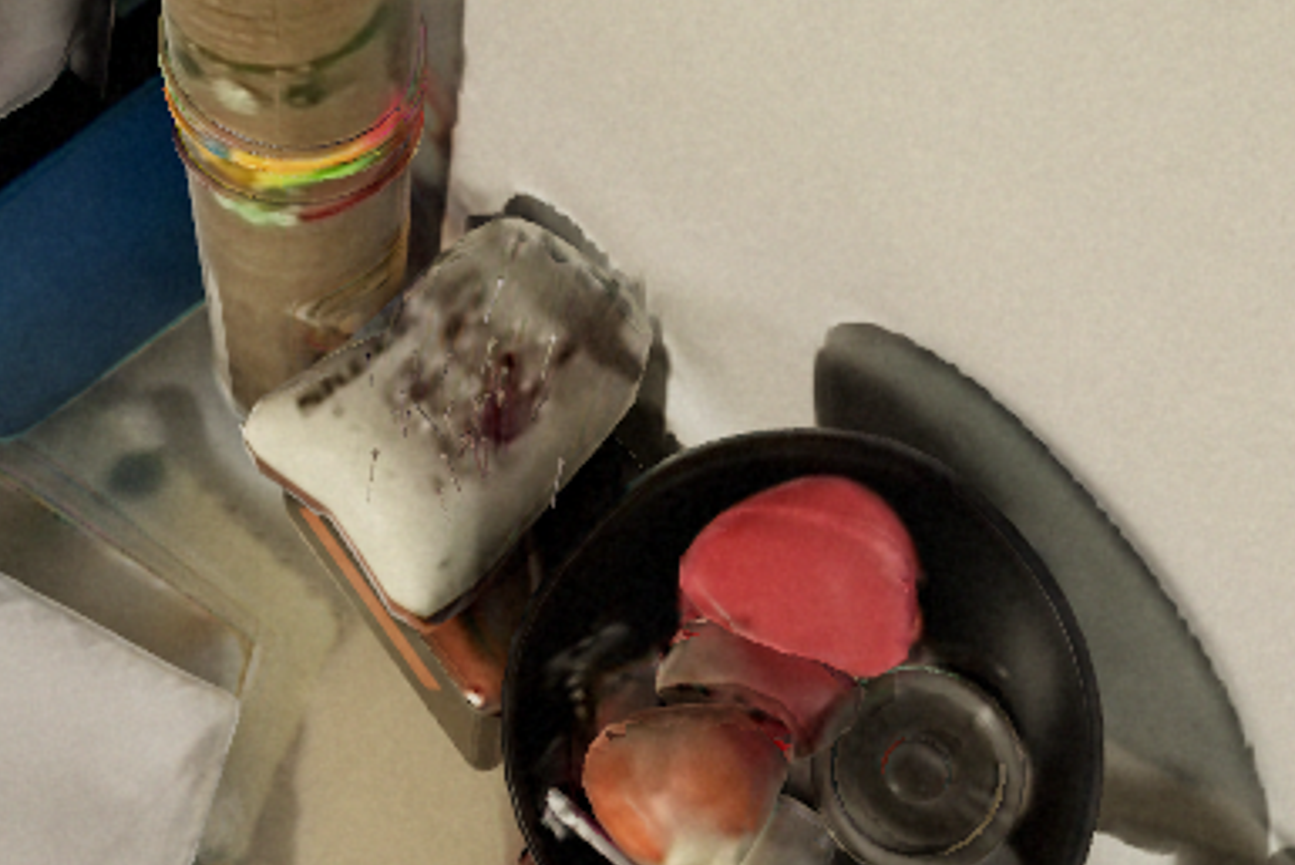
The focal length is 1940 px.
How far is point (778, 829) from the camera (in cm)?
38.0
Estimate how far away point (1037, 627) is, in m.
0.377
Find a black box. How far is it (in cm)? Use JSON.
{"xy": [368, 610], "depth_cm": 52.7}
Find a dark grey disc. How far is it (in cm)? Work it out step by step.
Position in the image: (933, 819)
Opposite edges: (868, 864), (976, 687)
Apparent size = √((976 − 868)² + (864 − 687)²) = 207 px
Physical size ≈ 4.1 cm
Depth = focal length × physical size / apparent size = 1940 × 4.1 / 207 = 38.4 cm
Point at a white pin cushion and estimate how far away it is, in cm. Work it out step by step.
Position in the image: (418, 395)
Opposite edges: (336, 527), (608, 275)
Apparent size = √((608 − 336)² + (527 − 275)²) = 371 px
Physical size ≈ 9.2 cm
Depth = focal length × physical size / apparent size = 1940 × 9.2 / 371 = 48.1 cm
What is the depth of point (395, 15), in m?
0.425
